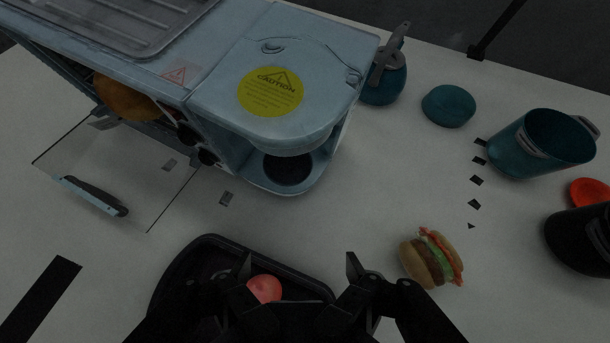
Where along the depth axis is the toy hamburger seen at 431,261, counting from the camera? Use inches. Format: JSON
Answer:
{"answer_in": 10.2}
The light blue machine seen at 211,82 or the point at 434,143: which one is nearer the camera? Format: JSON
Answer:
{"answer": "light blue machine seen at 211,82"}
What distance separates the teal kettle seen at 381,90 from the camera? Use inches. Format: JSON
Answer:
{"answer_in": 16.6}
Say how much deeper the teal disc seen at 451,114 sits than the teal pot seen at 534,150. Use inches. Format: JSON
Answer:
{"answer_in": 3.6}
